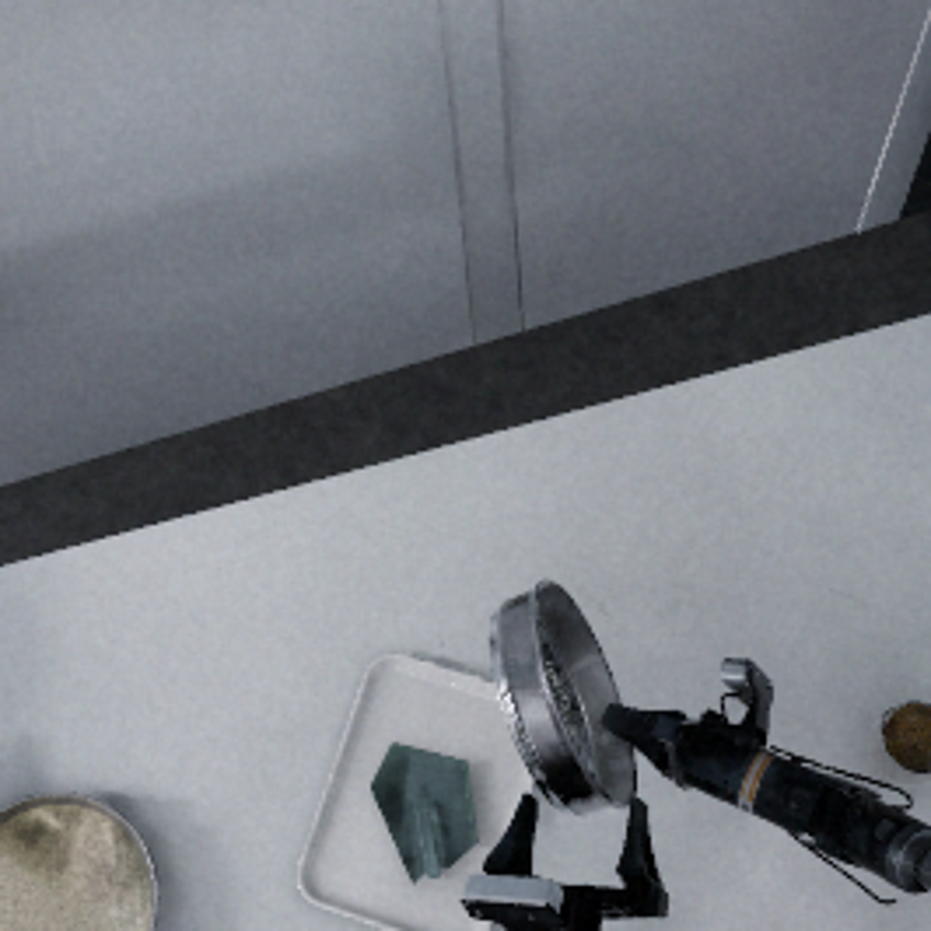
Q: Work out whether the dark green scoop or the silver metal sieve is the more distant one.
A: the dark green scoop
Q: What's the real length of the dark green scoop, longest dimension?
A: 13cm
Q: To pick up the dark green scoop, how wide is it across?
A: 9cm
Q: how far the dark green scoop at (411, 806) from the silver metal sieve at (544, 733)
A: 33cm
